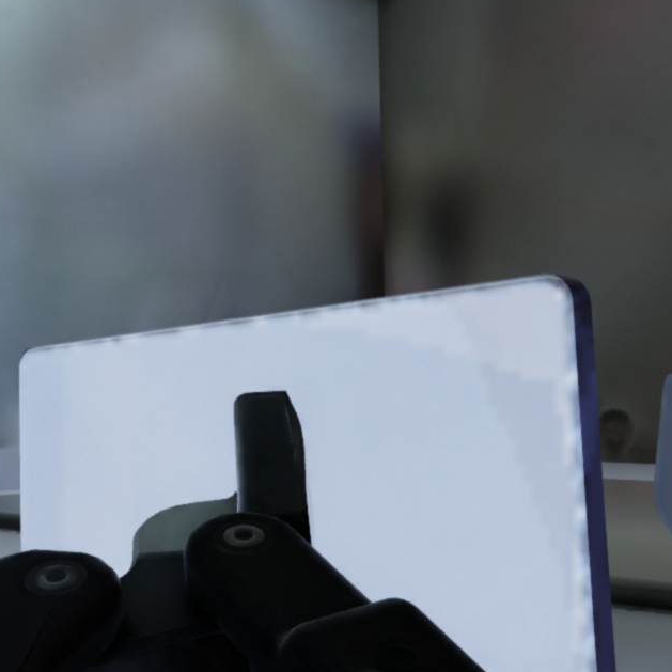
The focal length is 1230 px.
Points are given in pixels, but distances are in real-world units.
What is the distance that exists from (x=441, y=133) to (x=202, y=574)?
127.5 centimetres

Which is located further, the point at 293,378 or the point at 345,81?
the point at 345,81

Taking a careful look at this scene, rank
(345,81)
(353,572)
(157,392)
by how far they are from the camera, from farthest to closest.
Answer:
(345,81), (157,392), (353,572)

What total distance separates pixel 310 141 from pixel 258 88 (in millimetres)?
91

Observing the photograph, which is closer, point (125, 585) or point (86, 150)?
point (125, 585)

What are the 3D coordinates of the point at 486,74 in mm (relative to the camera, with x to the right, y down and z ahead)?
(162, -283, 1324)

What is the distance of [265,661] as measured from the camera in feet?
0.352

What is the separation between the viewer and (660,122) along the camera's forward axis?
118.9 centimetres

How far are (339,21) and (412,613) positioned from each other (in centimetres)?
131.6

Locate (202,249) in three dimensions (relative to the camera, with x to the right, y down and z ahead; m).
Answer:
(-0.131, -0.085, 1.193)

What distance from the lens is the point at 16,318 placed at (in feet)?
3.375

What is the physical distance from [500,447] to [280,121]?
1109 mm

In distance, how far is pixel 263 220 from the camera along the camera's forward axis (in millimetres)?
1258

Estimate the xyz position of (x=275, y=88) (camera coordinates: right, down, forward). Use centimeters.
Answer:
(-6.4, -26.1, 128.1)

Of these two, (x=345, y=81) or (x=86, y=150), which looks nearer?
(x=86, y=150)

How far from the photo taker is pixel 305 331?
0.779ft

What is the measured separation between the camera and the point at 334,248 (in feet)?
4.395

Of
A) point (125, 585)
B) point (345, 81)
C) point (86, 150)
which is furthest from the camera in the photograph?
point (345, 81)

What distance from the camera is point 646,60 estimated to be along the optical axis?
47.23 inches

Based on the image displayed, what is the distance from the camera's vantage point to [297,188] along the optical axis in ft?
4.264

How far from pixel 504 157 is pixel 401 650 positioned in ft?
4.063

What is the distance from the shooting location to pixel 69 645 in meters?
0.107

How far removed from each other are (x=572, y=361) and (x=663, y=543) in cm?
27.4
